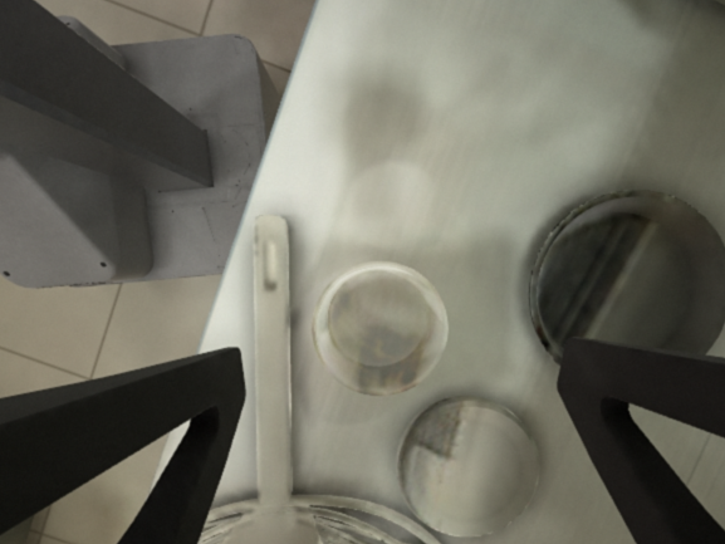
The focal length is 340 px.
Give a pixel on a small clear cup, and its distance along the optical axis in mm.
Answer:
(390, 327), 162 mm

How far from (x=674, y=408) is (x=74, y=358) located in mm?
1351

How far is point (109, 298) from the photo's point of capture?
101.5cm

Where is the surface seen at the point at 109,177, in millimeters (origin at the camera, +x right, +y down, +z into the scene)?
(-472, -175, 653)

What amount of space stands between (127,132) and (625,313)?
597mm

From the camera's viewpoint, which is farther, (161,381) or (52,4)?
(52,4)

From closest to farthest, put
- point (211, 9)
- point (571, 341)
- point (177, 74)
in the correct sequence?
point (571, 341), point (177, 74), point (211, 9)

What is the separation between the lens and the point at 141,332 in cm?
101.8

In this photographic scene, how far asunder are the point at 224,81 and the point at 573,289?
31.94 inches

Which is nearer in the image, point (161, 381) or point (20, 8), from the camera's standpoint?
point (161, 381)

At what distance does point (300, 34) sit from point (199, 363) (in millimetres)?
1147

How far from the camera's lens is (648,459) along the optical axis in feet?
0.194

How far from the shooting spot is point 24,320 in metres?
1.021

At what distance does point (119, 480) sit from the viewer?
3.405 ft

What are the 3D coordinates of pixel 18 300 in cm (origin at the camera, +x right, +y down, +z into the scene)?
(-101.4, 8.8, 101.9)

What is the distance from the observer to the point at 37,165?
21.73 inches

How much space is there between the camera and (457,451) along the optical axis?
157 millimetres

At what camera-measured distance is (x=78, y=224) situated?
1.959 feet
